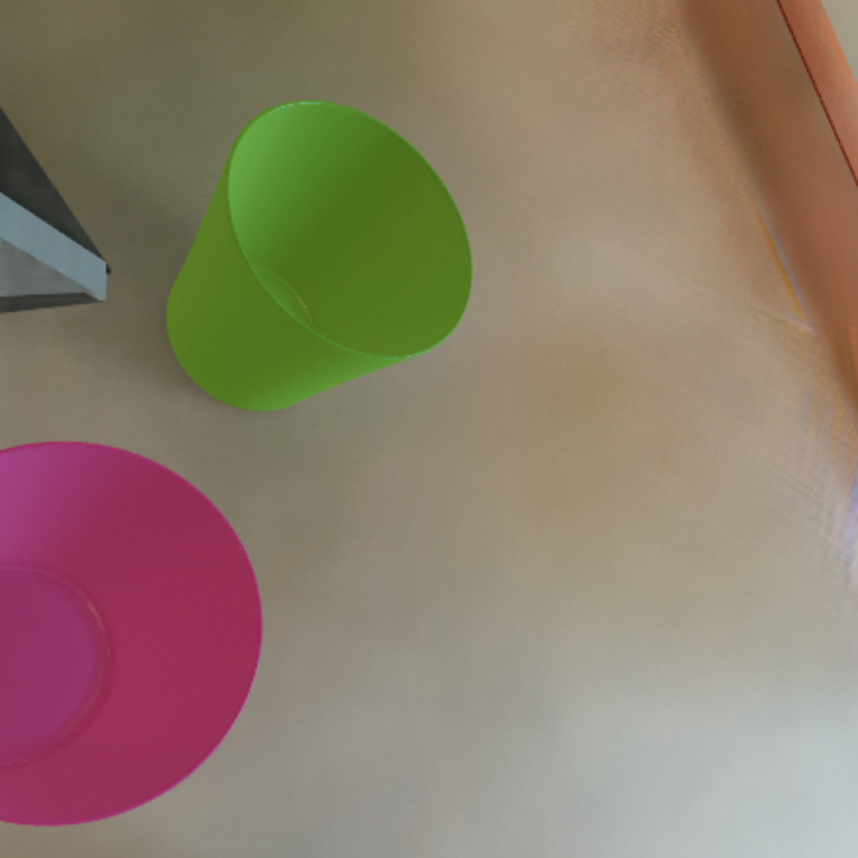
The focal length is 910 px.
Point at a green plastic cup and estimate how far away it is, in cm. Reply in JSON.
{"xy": [273, 279], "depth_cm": 33.3}
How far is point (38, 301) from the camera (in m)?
0.14
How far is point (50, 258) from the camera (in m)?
0.13
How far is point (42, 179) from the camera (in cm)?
12.7
